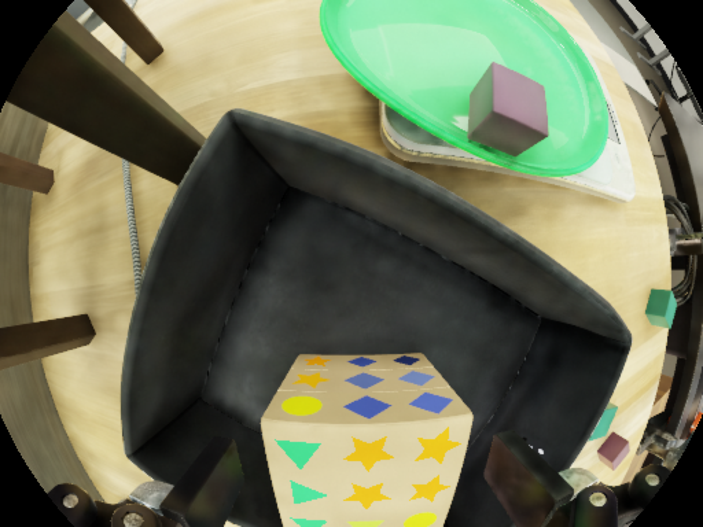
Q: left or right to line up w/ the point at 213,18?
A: Left
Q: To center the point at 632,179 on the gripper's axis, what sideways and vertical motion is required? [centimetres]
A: 20.3 centimetres to the right and 12.9 centimetres up
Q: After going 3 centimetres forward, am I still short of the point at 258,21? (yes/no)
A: Yes
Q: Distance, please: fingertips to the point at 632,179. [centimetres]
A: 24.2 centimetres
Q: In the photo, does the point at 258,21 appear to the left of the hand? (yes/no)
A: Yes
